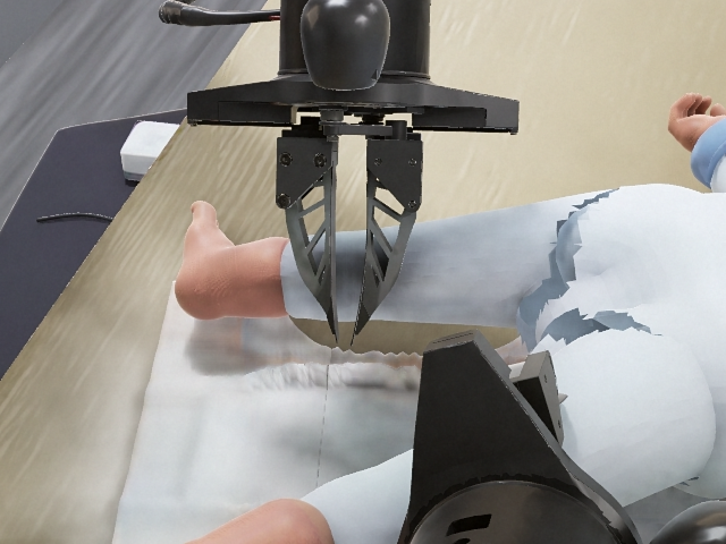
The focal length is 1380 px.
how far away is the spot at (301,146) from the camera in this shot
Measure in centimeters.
61.3 cm
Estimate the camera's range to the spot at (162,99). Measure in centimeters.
220.1 cm
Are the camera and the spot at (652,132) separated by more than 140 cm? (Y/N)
N
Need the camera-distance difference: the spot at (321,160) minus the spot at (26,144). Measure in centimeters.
-150.7 cm
